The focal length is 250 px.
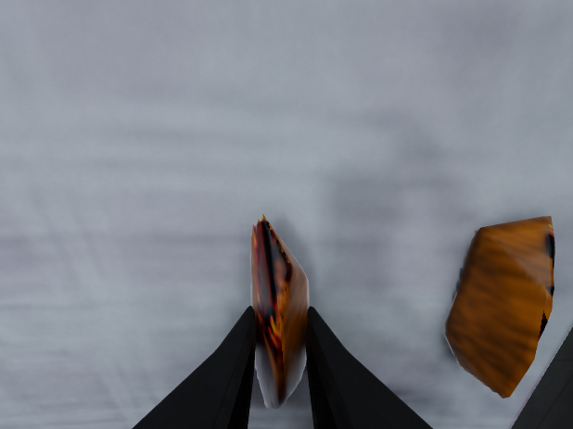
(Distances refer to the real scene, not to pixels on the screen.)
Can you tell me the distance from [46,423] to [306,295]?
0.201 meters

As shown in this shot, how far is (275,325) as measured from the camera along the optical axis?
0.072 m

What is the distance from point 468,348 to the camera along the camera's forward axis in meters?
0.120

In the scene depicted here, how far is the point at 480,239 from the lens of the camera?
111 mm

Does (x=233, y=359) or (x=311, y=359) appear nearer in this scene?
(x=233, y=359)

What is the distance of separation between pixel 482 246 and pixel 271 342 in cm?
10.0

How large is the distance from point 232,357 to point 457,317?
0.116 m

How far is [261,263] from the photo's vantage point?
3.16 inches

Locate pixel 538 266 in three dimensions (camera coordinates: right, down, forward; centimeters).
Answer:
(9.8, 2.2, 9.8)

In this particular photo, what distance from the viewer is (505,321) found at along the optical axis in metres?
0.104

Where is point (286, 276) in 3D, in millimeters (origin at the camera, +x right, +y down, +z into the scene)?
(0, 21, 74)

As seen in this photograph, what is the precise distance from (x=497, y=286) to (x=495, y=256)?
13 mm

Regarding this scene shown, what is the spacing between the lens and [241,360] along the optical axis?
0.069 metres

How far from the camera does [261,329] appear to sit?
0.289 ft

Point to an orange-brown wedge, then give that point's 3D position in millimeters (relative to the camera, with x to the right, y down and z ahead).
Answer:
(287, 342), at (0, 42, 77)

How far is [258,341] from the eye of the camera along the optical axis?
0.321 feet

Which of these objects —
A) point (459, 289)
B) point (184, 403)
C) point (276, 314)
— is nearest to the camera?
point (184, 403)

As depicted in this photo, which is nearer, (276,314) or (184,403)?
(184,403)
